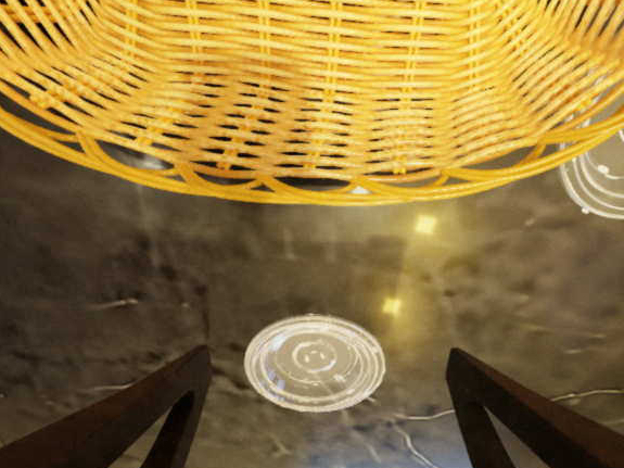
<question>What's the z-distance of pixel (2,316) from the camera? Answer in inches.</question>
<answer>7.9 in</answer>
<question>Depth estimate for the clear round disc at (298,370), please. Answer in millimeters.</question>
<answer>206 mm</answer>
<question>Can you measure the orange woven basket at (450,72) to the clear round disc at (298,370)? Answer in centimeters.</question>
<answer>19.4 cm</answer>
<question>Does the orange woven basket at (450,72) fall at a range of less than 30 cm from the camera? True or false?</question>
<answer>true</answer>
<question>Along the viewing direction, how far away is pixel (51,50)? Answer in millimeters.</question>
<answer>113 mm</answer>
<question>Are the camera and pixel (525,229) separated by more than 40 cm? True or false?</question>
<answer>false</answer>
